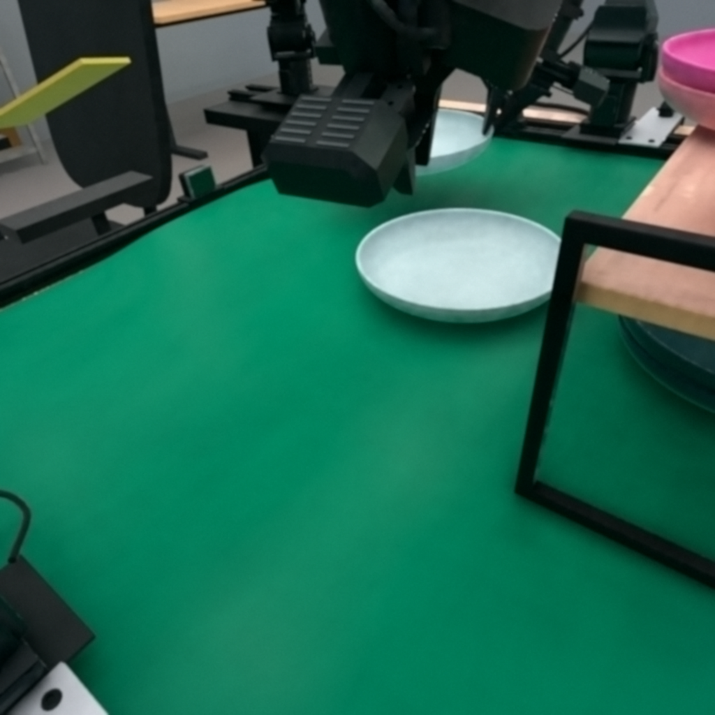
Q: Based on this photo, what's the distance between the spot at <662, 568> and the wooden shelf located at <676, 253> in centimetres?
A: The straight-line distance between the spot at <662, 568> and the wooden shelf located at <676, 253> is 18.0 cm.
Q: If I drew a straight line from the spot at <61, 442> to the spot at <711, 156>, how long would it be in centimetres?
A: The Euclidean distance from the spot at <61, 442> to the spot at <711, 156> measures 48.3 cm.
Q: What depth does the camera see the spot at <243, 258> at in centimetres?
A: In this image, the depth of the spot at <243, 258> is roughly 59.3 cm.
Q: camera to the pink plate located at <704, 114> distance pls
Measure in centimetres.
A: The distance from the camera to the pink plate located at <704, 114> is 35.4 cm.
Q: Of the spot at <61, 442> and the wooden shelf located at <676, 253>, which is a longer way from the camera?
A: Between the spot at <61, 442> and the wooden shelf located at <676, 253>, the more distant from the lens is the spot at <61, 442>.
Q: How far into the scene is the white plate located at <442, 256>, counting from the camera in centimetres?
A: The distance between the lens and the white plate located at <442, 256> is 55.9 cm.
